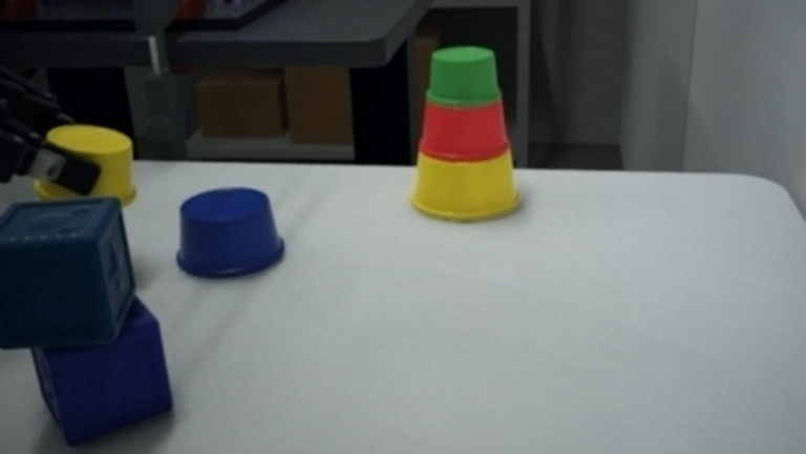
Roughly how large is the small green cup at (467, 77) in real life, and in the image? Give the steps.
Physical size: about 4.9 cm
Edges: (430, 77), (496, 77)
Size in pixels = 496 - 430 = 66 px
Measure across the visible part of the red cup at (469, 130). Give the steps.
Physical size: about 6.1 cm
Edges: (424, 132), (504, 130)
Size in pixels = sqrt((504 - 424)^2 + (132 - 130)^2) = 80 px
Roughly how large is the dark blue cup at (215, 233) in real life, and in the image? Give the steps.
Physical size: about 6.6 cm
Edges: (179, 236), (276, 229)
Size in pixels = sqrt((276 - 179)^2 + (236 - 229)^2) = 97 px
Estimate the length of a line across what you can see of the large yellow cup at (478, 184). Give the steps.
Physical size: about 7.8 cm
Edges: (414, 186), (515, 184)
Size in pixels = sqrt((515 - 414)^2 + (186 - 184)^2) = 101 px
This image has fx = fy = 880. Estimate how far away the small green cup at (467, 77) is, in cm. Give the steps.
Distance from the camera = focal length * physical size / size in pixels = 880 * 4.9 / 66 = 65.3 cm
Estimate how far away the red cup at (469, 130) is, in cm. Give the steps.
Distance from the camera = focal length * physical size / size in pixels = 880 * 6.1 / 80 = 67.1 cm
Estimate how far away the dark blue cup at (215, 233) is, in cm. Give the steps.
Distance from the camera = focal length * physical size / size in pixels = 880 * 6.6 / 97 = 59.9 cm
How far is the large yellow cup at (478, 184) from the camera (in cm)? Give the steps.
Distance from the camera = focal length * physical size / size in pixels = 880 * 7.8 / 101 = 68.0 cm
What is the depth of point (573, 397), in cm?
45.2
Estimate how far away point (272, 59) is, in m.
0.804
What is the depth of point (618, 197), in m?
0.696
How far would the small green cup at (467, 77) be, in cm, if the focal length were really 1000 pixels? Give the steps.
Distance from the camera = focal length * physical size / size in pixels = 1000 * 4.9 / 66 = 74.2 cm
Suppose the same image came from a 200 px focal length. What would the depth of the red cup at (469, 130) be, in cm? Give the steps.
Distance from the camera = focal length * physical size / size in pixels = 200 * 6.1 / 80 = 15.2 cm
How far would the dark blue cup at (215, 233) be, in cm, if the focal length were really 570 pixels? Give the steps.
Distance from the camera = focal length * physical size / size in pixels = 570 * 6.6 / 97 = 38.8 cm
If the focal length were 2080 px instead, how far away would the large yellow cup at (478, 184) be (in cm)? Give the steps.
Distance from the camera = focal length * physical size / size in pixels = 2080 * 7.8 / 101 = 160.6 cm
